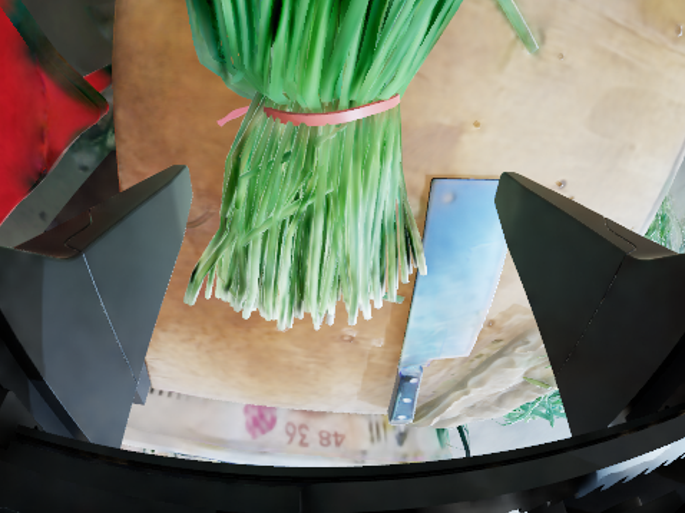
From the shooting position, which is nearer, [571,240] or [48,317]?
[48,317]

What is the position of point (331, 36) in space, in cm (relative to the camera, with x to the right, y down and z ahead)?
(-0.3, -8.0, 14.1)

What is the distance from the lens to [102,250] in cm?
6.6

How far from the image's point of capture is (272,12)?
136 mm

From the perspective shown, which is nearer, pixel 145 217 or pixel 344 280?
pixel 145 217

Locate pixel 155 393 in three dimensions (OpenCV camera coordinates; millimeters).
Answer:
(-265, 205, 555)

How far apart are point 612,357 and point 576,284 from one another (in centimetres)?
1.8

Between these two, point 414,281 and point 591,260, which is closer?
point 591,260

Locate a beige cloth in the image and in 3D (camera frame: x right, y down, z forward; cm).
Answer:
(523, 370), at (17.7, 11.4, 38.2)

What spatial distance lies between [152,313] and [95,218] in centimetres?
2.7

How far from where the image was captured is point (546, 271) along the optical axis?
93 mm

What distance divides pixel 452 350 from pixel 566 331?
0.927 ft

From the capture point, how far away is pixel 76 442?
0.148 ft

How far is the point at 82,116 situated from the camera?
0.34 meters

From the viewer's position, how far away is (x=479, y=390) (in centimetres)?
39.4

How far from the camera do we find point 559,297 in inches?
3.51

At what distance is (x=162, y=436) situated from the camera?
1.634 feet

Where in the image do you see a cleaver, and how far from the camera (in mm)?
(453, 242), 288 mm

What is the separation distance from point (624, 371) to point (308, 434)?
1.928ft
